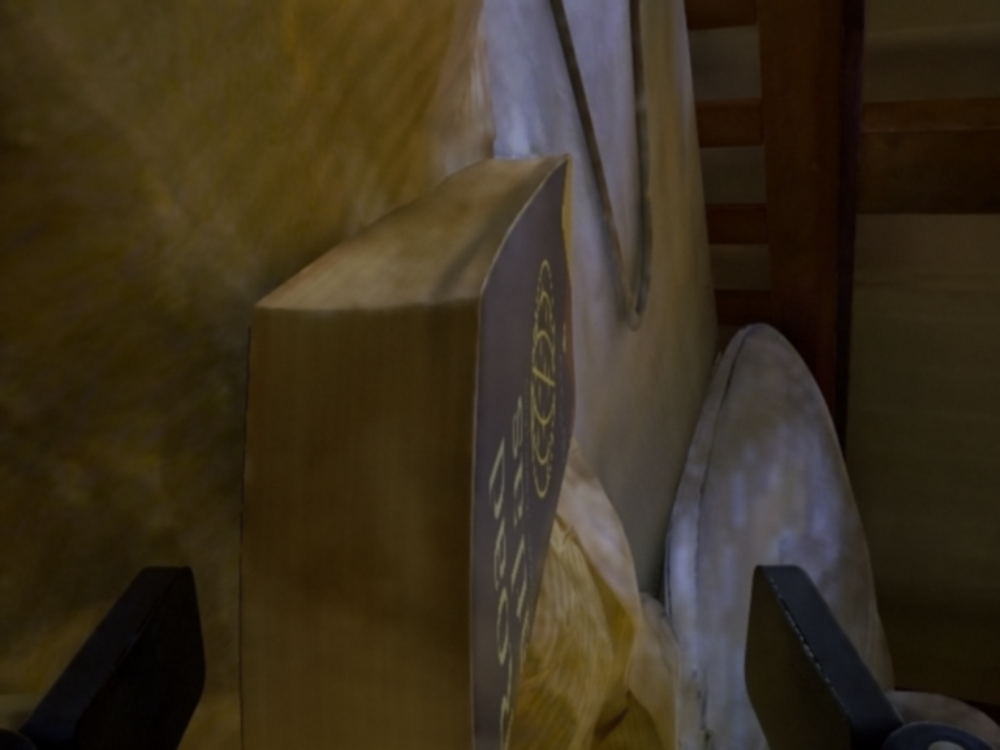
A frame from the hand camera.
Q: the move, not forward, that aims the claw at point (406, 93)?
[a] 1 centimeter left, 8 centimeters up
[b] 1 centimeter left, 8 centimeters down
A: a
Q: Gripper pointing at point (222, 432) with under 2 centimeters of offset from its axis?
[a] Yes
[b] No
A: b
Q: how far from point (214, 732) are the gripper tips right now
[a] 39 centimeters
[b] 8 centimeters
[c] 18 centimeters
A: b
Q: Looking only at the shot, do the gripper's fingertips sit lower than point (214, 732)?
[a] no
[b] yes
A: a
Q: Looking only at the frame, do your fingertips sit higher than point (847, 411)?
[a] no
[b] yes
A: a
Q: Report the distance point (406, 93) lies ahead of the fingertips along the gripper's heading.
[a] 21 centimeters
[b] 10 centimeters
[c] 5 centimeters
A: c
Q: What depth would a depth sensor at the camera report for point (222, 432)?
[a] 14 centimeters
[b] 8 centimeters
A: a
